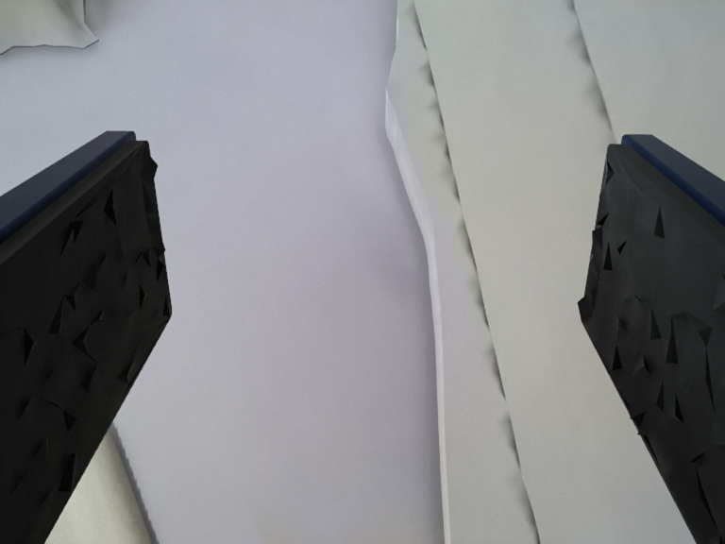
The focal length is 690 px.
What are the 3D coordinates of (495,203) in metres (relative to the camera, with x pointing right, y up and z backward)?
(0.054, 0.028, -0.281)

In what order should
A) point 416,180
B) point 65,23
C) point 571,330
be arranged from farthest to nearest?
point 65,23 > point 416,180 > point 571,330

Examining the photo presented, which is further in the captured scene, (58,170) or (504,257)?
(504,257)

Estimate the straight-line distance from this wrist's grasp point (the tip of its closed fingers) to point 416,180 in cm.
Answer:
23.0

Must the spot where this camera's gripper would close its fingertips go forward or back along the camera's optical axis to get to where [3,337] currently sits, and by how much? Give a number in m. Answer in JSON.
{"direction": "back", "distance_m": 0.038}

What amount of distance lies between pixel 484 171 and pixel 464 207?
17 mm

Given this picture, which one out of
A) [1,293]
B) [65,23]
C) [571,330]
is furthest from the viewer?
[65,23]

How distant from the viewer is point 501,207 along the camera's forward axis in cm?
27.8

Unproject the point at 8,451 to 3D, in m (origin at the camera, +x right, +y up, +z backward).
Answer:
(-0.028, -0.014, -0.054)

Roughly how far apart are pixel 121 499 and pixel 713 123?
28.3 centimetres

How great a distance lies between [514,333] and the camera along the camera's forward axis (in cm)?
26.9

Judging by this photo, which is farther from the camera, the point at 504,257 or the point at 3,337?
the point at 504,257

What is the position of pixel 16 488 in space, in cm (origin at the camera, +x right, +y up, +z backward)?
(-2.7, -1.7, -5.4)

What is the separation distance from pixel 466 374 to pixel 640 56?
136mm

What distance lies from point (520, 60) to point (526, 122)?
0.086ft

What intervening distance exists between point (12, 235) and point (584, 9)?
0.801 feet

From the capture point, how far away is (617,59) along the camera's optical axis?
0.242 metres

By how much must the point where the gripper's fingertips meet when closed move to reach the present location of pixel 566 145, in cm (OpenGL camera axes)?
(7.5, 4.2, -16.6)

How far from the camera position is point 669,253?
6.6 cm

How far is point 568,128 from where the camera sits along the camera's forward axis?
0.257 m

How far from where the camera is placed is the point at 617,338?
0.259 feet

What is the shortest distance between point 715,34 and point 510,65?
0.081m

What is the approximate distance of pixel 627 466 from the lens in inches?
9.17

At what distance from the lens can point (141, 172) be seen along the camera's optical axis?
0.084m

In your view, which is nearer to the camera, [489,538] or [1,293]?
[1,293]

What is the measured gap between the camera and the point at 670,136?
22.6 cm

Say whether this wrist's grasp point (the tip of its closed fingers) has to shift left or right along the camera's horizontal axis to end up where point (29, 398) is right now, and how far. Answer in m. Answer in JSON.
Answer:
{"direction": "left", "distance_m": 0.029}
